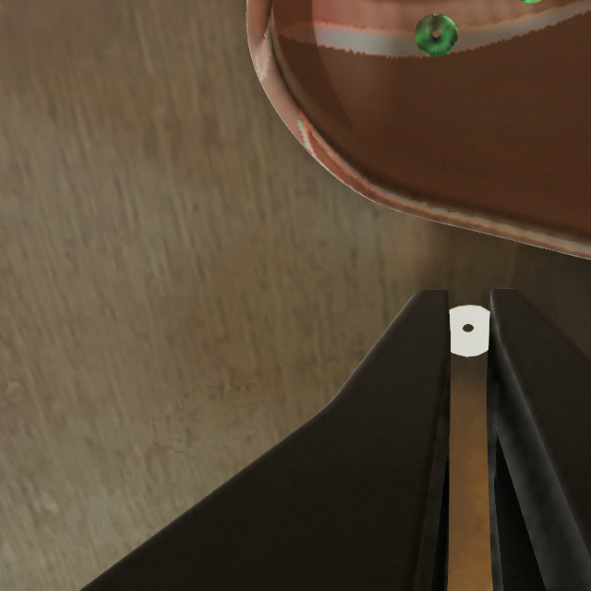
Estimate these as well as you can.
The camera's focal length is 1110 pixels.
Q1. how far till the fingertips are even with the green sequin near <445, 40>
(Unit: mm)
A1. Approximately 57 mm.

